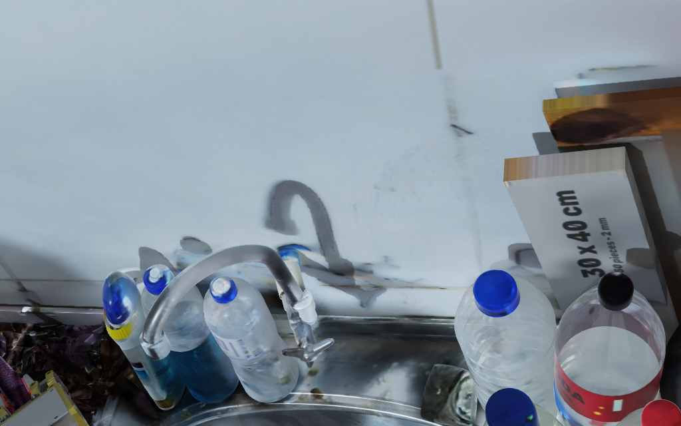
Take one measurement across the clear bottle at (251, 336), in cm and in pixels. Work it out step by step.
True size ≈ 6.1 cm
Endpoints: (223, 351), (275, 324)
Apparent size = √((275 − 223)² + (351 − 324)²) = 59 px
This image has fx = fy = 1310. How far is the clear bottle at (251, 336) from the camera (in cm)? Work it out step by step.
Distance from the camera = focal length × true size / apparent size = 1310 × 6.1 / 59 = 135.4 cm
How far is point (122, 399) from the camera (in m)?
1.52
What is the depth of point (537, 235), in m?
1.16
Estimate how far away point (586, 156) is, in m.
1.08
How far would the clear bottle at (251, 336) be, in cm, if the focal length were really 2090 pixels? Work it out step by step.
Distance from the camera = focal length × true size / apparent size = 2090 × 6.1 / 59 = 216.1 cm
